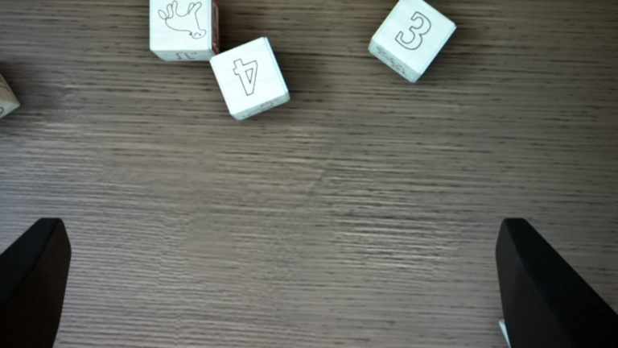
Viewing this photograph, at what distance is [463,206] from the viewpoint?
37.6cm

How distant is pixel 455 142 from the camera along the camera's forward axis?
37.7cm

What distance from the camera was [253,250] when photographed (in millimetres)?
376

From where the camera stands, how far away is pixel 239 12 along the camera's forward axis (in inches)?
14.95

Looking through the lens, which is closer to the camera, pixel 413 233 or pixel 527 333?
pixel 527 333

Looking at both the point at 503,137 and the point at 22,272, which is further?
the point at 503,137

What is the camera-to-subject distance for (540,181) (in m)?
0.376

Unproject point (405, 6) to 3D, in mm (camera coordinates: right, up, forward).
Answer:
(46, 80, 349)

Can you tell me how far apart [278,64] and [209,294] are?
0.407 feet

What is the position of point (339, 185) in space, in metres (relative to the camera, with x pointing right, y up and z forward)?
(0.016, -0.006, 0.377)

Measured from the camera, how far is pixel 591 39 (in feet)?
1.239

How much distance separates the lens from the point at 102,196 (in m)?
0.378

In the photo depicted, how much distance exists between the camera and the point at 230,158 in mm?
378

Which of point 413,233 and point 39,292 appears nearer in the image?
point 39,292

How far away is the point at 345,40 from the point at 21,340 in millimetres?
279

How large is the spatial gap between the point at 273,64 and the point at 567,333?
25.4 cm

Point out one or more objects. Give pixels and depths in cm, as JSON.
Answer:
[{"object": "white cube", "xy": [258, 72], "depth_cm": 34.9}]

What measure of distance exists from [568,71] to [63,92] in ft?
0.857
